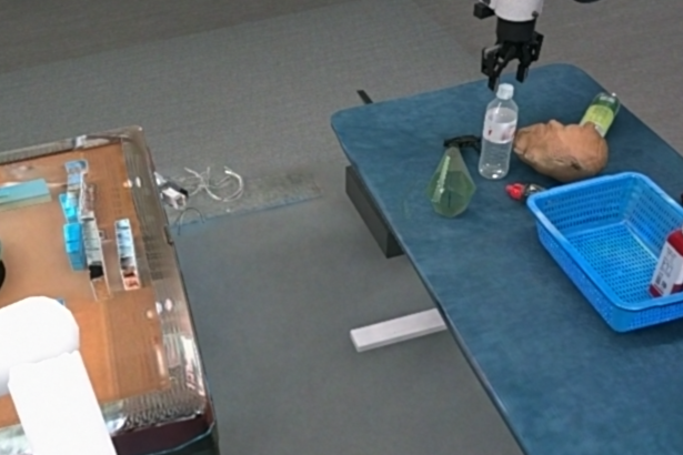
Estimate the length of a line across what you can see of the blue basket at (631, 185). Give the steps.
Actual size ≈ 26.1 cm
Edge pixels: (579, 289), (679, 206)
Size in pixels = √((679 - 579)² + (289 - 206)²) = 130 px
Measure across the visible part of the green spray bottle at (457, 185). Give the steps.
Actual size ≈ 9.4 cm
Edge pixels: (434, 173), (473, 194)
Size in pixels = √((473 - 434)² + (194 - 173)²) = 44 px
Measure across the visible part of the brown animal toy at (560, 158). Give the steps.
Actual size ≈ 12.6 cm
Edge pixels: (560, 123), (560, 180)
Size in pixels = 180 - 123 = 57 px
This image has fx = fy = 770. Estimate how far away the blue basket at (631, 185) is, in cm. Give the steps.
Distance from the camera = focal length · actual size / size in pixels = 770 · 26.1 / 130 = 154.6 cm
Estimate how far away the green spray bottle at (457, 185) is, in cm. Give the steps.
Distance from the camera = focal length · actual size / size in pixels = 770 · 9.4 / 44 = 164.5 cm
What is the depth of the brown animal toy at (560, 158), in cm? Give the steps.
Distance from the camera = focal length · actual size / size in pixels = 770 · 12.6 / 57 = 170.2 cm
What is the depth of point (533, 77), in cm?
209.6
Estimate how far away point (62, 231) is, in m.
1.796
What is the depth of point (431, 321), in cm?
239.5
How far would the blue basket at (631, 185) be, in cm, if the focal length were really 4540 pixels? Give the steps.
Distance from the camera = focal length · actual size / size in pixels = 4540 · 26.1 / 130 = 911.5 cm
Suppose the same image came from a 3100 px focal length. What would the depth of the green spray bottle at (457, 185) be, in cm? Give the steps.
Distance from the camera = focal length · actual size / size in pixels = 3100 · 9.4 / 44 = 662.3 cm
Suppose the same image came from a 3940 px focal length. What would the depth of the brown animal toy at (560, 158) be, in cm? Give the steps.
Distance from the camera = focal length · actual size / size in pixels = 3940 · 12.6 / 57 = 870.9 cm
